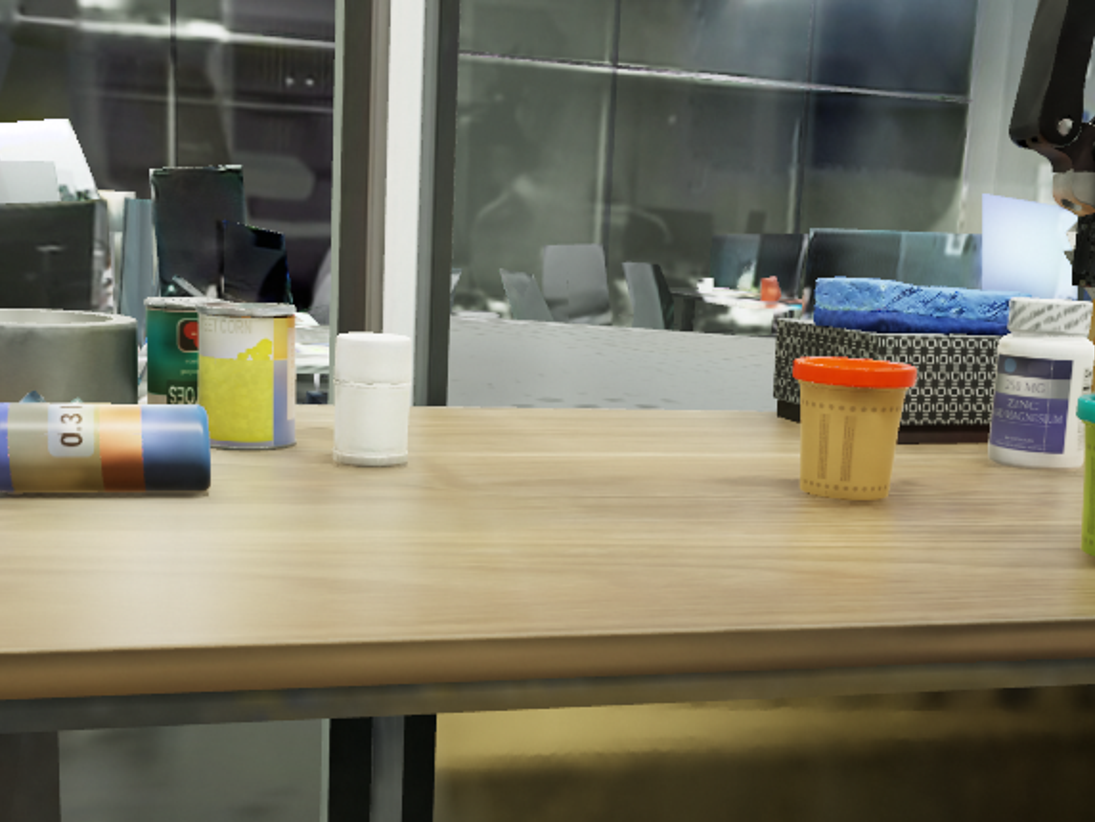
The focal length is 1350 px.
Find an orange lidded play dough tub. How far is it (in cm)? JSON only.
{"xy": [841, 441], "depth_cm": 56.0}
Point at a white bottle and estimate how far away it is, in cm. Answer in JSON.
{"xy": [1050, 426], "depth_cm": 66.2}
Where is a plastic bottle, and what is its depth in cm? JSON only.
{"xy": [0, 435], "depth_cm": 49.0}
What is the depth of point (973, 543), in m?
0.499
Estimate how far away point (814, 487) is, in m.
0.571
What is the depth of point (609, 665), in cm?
36.7
